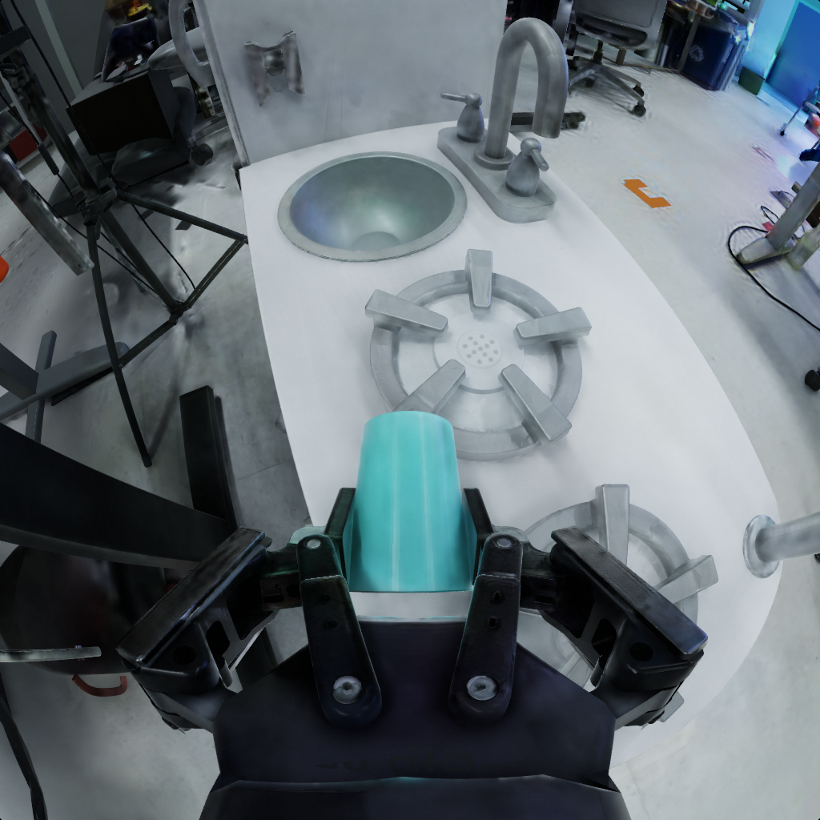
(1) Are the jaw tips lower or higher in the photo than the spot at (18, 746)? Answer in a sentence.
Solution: The jaw tips are higher in the photo.
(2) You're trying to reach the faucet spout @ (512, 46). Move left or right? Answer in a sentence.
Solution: To grasp the faucet spout @ (512, 46), the jaws have to slide right.
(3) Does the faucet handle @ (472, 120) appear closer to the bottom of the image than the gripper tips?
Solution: No.
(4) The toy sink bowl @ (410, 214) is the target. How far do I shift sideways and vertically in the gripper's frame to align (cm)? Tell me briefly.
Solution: Go 0.1 centimetres to the right and 16.9 centimetres up.
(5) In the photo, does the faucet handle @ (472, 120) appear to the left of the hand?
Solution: No.
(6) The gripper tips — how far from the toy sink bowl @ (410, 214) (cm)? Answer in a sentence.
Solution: The toy sink bowl @ (410, 214) sits 31.4 centimetres from the gripper's fingertips.
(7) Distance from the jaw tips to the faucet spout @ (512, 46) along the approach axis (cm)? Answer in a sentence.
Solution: The fingertips would come level with the faucet spout @ (512, 46) after a forward move of 12.0 centimetres.
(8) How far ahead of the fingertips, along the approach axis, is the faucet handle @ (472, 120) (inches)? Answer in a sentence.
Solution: Only counting the approach direction, the faucet handle @ (472, 120) is forward of the fingertip plane by 9.0 inches.
